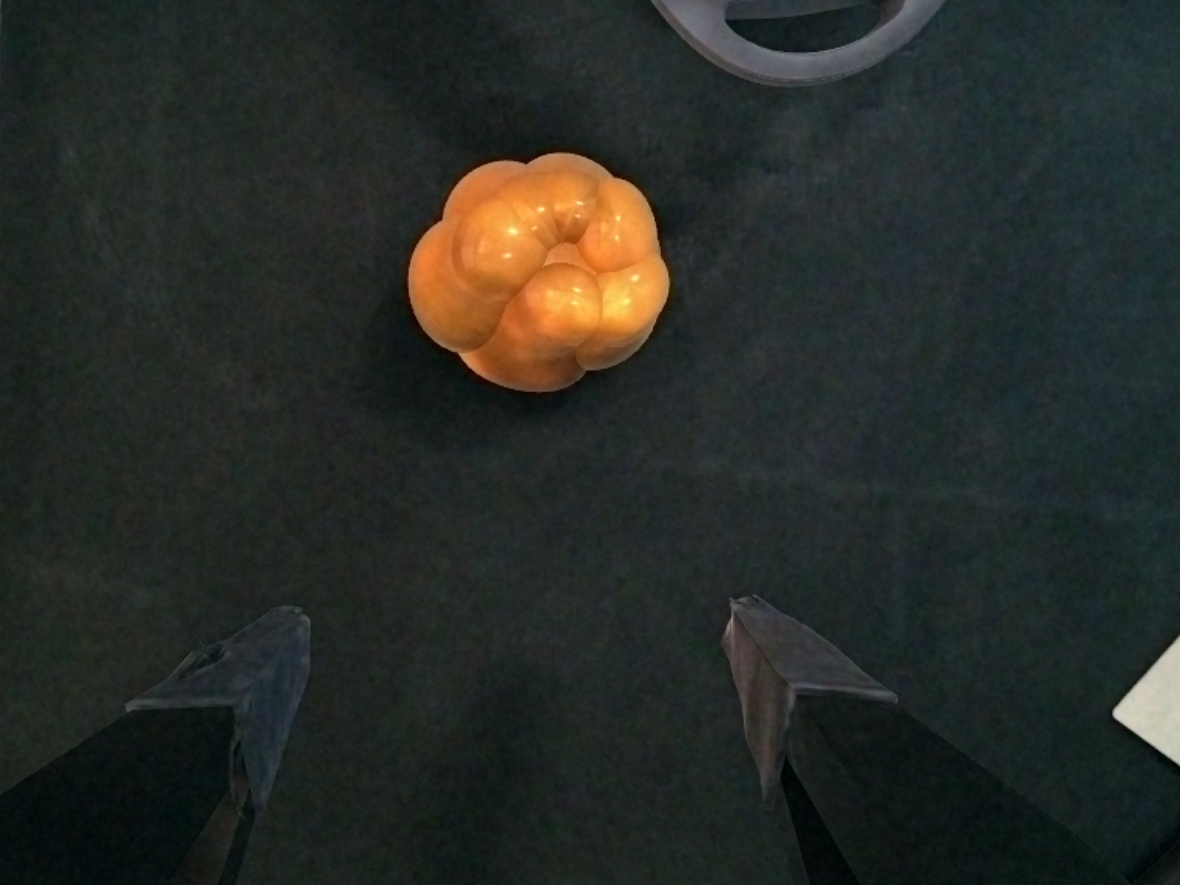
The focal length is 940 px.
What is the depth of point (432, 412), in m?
0.22
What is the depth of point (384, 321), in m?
0.21
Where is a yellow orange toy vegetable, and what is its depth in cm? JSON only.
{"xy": [523, 245], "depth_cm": 15.0}
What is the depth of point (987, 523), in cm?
22.3
